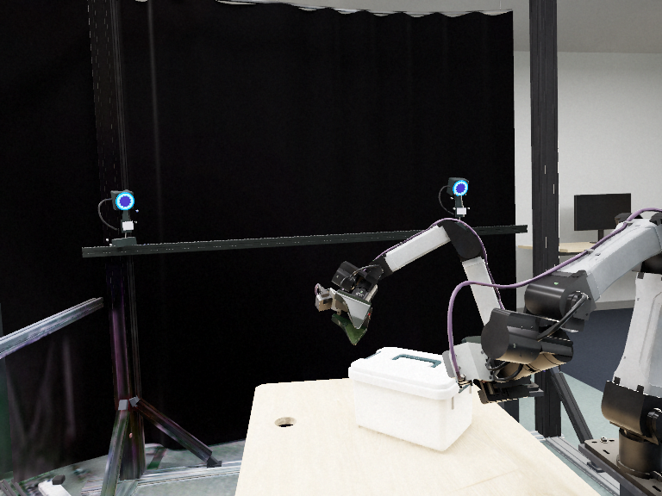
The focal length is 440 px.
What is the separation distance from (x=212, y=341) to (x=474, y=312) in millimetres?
1391

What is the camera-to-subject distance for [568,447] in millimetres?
1975

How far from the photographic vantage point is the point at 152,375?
217.1cm

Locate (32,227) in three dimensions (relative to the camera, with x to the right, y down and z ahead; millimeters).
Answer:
(-1296, -88, 1911)

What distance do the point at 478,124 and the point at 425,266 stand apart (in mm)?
806

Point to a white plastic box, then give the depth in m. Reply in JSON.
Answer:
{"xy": [379, 413], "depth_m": 0.940}

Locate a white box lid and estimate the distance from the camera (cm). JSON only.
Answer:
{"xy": [404, 372], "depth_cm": 91.7}

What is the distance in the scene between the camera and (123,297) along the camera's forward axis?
1.821 meters

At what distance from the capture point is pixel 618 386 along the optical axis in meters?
0.732

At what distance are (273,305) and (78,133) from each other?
1196mm

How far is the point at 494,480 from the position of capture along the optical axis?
0.766 metres

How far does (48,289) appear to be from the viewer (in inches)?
77.21

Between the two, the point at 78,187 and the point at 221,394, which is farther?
the point at 221,394

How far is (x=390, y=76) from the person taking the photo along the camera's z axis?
7.568 ft

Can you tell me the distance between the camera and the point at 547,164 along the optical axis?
1996 millimetres

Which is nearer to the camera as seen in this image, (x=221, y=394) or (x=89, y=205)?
(x=89, y=205)

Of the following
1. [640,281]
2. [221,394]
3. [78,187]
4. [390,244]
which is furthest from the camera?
[390,244]

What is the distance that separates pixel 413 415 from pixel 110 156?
5.114 ft

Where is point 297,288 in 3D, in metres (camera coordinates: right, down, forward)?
(-0.168, 0.203, 2.232)
